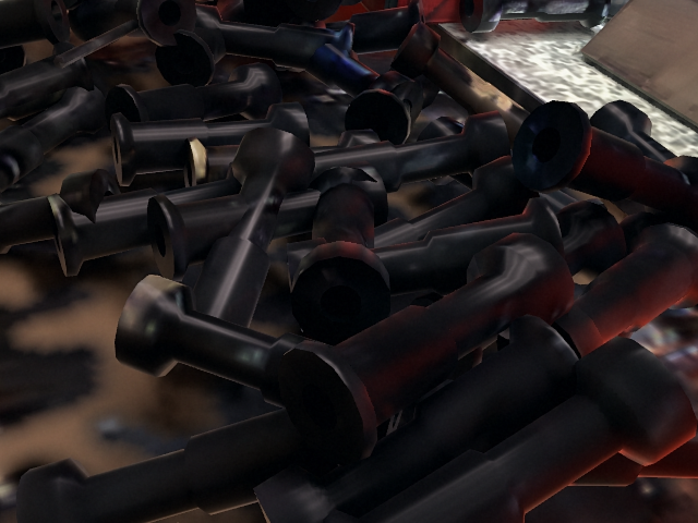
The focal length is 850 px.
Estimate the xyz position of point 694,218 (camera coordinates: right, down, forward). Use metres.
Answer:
(0.107, -0.013, 0.266)

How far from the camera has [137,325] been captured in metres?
0.207

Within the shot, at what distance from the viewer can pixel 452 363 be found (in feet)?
0.597

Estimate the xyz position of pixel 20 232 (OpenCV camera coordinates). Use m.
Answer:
(-0.105, -0.009, 0.268)

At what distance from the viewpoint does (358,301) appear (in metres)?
0.216

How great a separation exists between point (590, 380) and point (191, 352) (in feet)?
0.314

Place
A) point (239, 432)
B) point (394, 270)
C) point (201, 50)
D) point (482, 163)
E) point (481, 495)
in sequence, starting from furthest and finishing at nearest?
point (201, 50) > point (482, 163) > point (394, 270) > point (239, 432) > point (481, 495)

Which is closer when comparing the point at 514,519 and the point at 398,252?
the point at 514,519

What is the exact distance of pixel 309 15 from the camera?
14.14 inches

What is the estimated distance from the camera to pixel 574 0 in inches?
16.70

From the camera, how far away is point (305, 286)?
0.207 meters

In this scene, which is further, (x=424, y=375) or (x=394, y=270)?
(x=394, y=270)

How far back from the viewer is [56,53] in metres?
0.337

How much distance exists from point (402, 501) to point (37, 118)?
23.1cm

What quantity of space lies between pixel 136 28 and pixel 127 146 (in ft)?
0.256

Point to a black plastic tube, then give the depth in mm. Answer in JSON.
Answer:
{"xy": [225, 274], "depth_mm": 238}

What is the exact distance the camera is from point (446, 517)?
15.8cm
